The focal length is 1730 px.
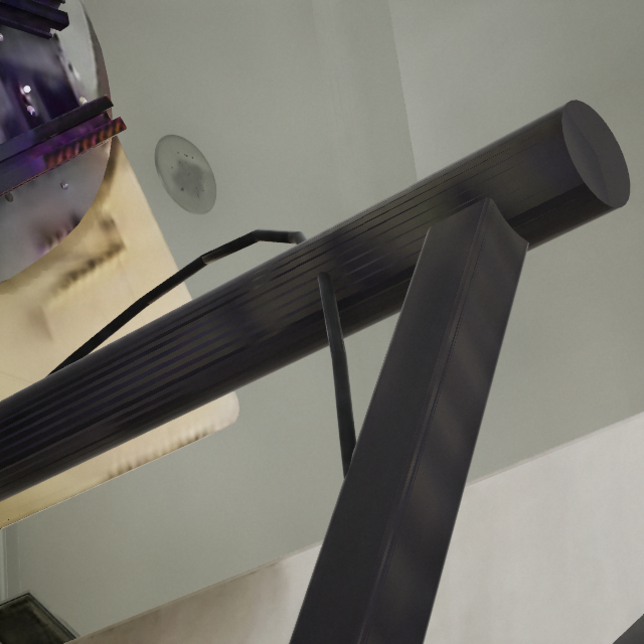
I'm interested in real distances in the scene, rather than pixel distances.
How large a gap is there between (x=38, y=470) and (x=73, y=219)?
0.769 ft

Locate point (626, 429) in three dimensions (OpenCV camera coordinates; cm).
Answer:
(19.0, 6.7, 107.7)

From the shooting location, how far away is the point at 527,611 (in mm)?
1091

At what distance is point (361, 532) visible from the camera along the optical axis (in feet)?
1.343

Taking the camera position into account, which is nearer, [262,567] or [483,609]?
[483,609]

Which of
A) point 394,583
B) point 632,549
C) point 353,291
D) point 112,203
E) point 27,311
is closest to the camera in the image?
point 394,583

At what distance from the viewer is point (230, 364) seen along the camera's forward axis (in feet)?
1.852

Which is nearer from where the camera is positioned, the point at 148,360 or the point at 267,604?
the point at 148,360

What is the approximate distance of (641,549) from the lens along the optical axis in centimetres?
104.8

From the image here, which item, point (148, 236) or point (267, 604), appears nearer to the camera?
point (148, 236)

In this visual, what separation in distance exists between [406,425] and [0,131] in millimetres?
439

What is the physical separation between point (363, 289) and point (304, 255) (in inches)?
0.99

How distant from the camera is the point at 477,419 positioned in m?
0.447

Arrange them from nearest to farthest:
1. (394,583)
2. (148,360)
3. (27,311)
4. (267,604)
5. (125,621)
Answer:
(394,583), (148,360), (27,311), (267,604), (125,621)

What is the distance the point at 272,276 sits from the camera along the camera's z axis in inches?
21.64

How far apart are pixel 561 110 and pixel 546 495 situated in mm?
641

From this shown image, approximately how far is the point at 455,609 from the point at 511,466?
10.0 cm

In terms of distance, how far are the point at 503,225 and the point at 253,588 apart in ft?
2.602

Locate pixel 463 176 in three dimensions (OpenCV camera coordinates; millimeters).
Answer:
(41, -43, 506)

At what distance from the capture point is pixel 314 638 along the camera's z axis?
39.0cm

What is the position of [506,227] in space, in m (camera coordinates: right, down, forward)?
(0.053, -0.027, 0.497)

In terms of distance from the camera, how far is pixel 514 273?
1.610ft

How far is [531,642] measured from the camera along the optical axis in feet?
3.555
